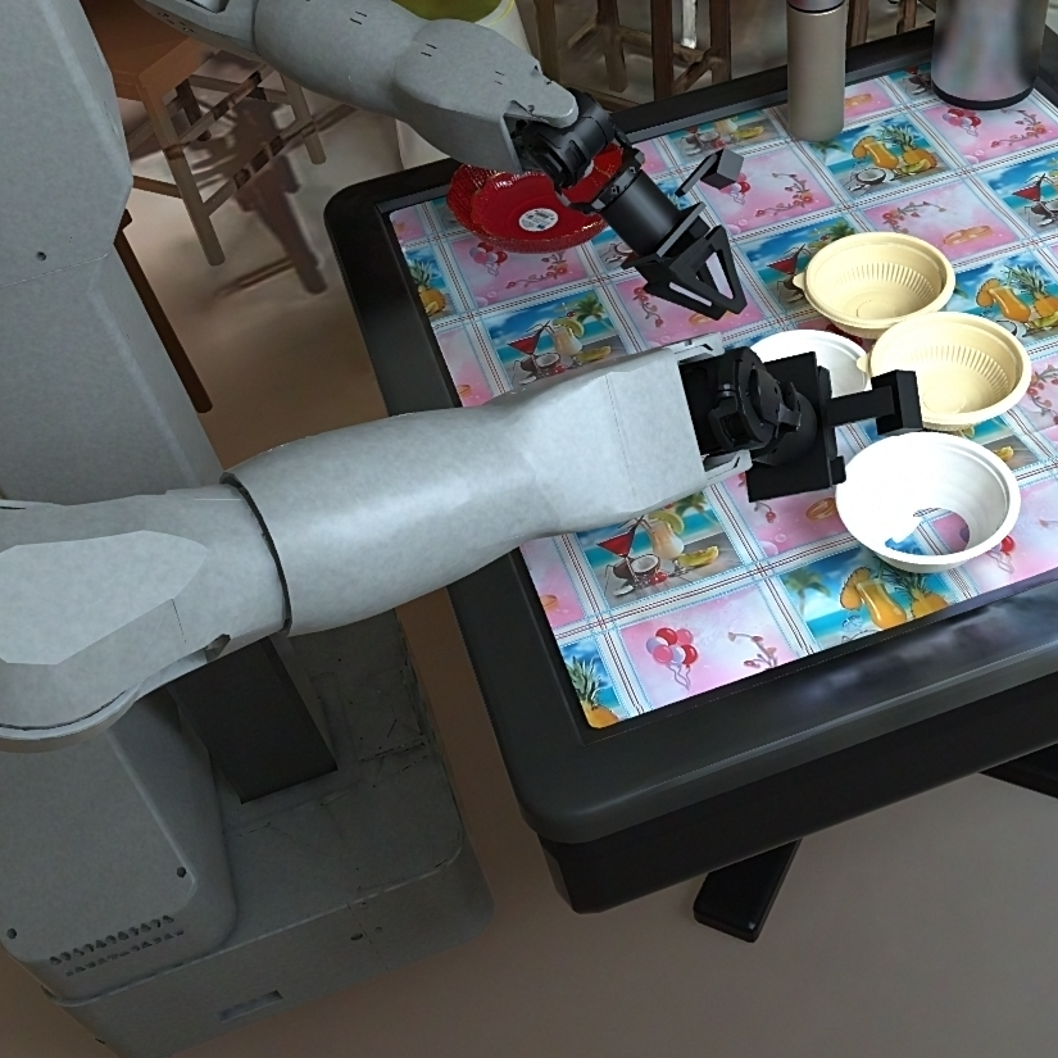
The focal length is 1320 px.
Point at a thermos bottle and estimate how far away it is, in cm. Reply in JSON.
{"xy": [822, 80], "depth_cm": 150.4}
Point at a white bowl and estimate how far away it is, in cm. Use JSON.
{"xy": [972, 471], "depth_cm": 116.1}
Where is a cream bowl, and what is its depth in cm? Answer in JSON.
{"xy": [962, 391], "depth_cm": 127.8}
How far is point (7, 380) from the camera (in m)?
1.060
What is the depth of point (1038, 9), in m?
1.495
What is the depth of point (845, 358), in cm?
127.5
